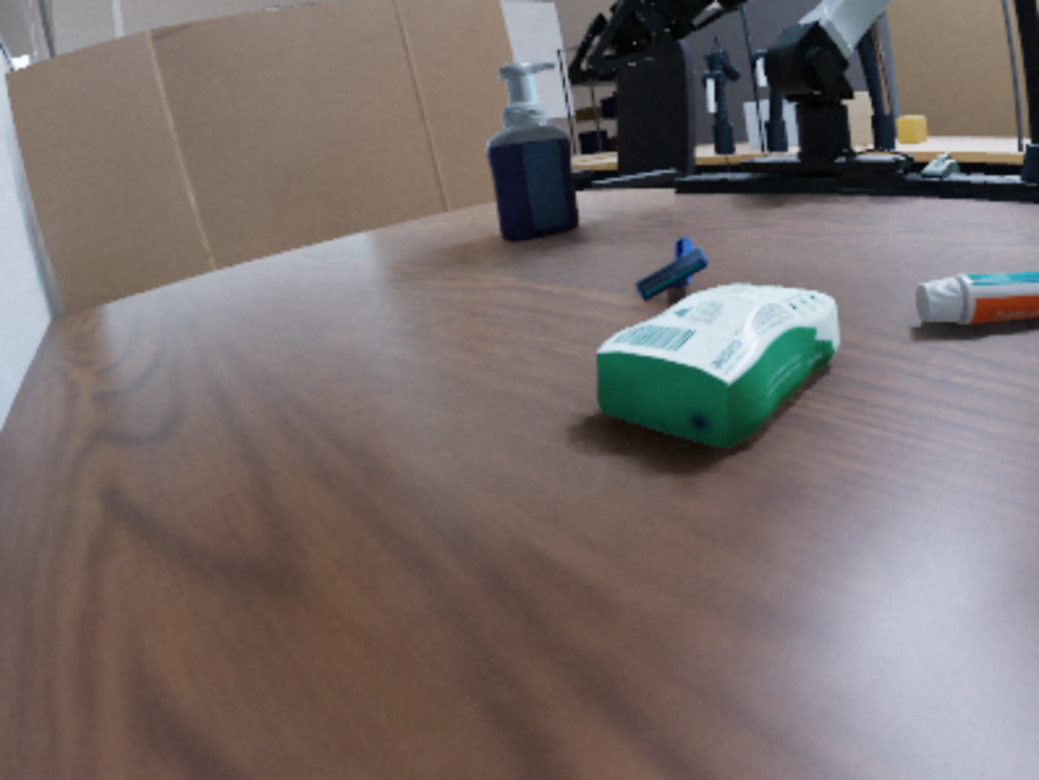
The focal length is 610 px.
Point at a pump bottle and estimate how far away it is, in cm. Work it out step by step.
Pixel: (537, 166)
Edge pixels: (524, 125), (543, 237)
Span in pixels = √((543 − 524)² + (237 − 125)²) = 114 px
Real span ≈ 10.7 cm
Distance from the camera = focal length × real span / span in pixels = 610 × 10.7 / 114 = 57.3 cm
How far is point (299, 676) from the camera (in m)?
0.11
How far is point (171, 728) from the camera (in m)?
0.09
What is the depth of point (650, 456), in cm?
17.2
